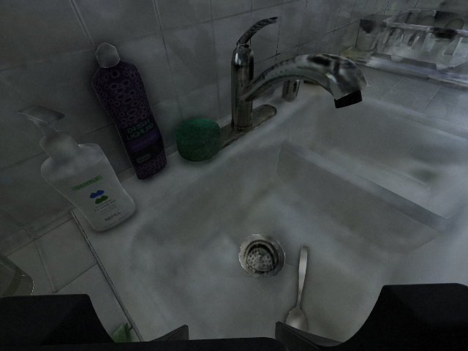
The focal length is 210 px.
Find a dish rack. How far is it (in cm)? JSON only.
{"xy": [382, 28], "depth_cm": 76.6}
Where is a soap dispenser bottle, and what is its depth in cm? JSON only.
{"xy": [101, 189], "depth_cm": 30.4}
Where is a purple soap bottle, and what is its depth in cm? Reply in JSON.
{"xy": [144, 147], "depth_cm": 38.7}
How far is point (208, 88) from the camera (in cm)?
47.8
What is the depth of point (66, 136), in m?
0.26
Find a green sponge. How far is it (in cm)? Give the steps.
Location: (207, 137)
Opposite edges: (175, 141), (220, 138)
Apparent size = √((220 - 175)² + (141 - 138)²) = 45 px
Real size ≈ 9.4 cm
Distance from the camera = focal length × real size / apparent size = 210 × 9.4 / 45 = 43.9 cm
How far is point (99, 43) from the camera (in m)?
0.30
